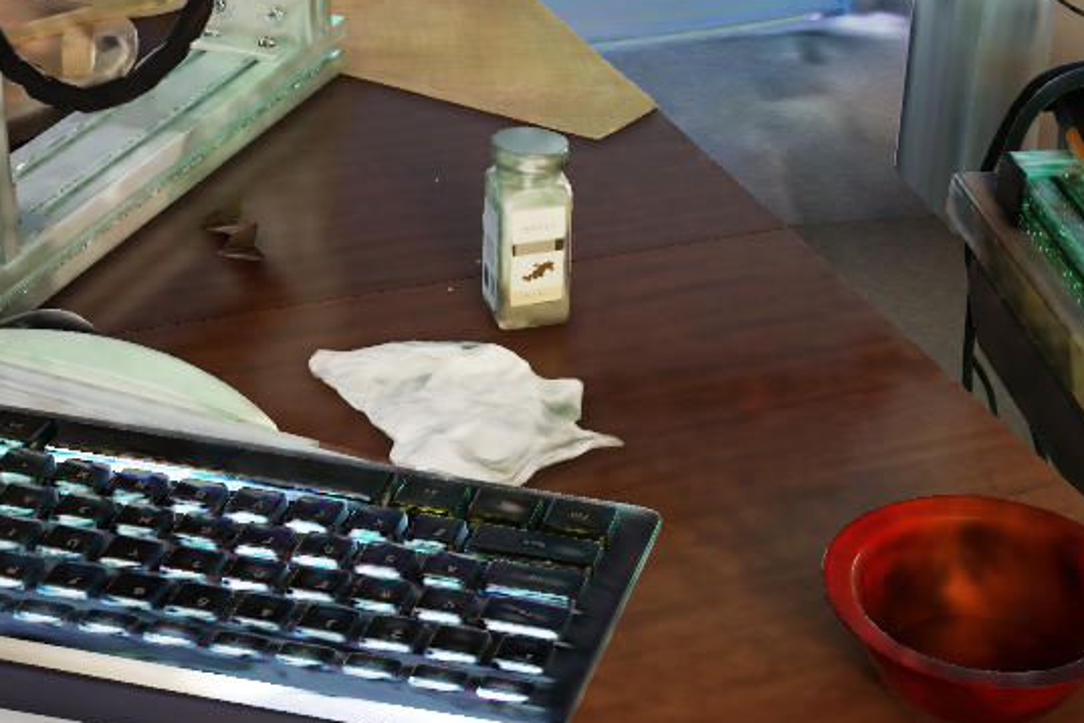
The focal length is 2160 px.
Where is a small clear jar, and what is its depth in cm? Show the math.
Location: (531, 241)
Endpoints: (482, 247), (571, 247)
Span in pixels = 571 - 482 = 89 px
Physical span ≈ 5.2 cm
Depth = focal length * physical span / span in pixels = 2160 * 5.2 / 89 = 126.2 cm
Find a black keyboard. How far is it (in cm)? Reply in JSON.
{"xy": [69, 600], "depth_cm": 61.4}
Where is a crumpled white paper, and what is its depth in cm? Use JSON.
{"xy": [435, 427], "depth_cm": 111.6}
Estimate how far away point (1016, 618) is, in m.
1.009
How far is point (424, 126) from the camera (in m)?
1.477
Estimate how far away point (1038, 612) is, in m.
1.005
